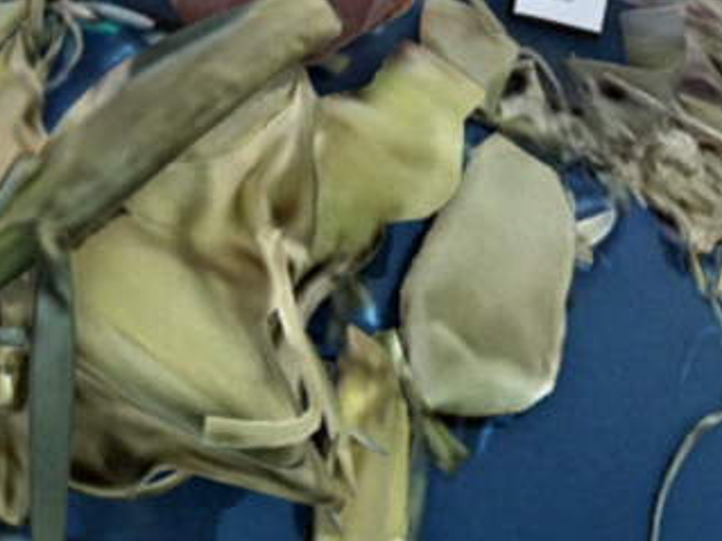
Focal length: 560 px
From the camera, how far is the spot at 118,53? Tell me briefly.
I'd estimate 28.2 cm.
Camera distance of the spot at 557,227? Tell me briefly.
The camera is 23.5 cm from the spot at 557,227.
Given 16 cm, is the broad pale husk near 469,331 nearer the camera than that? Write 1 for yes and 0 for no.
0
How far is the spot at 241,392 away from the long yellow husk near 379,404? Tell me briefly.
Looks like 8.9 cm.
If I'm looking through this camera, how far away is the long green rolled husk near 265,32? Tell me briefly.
The depth is 20.5 cm.
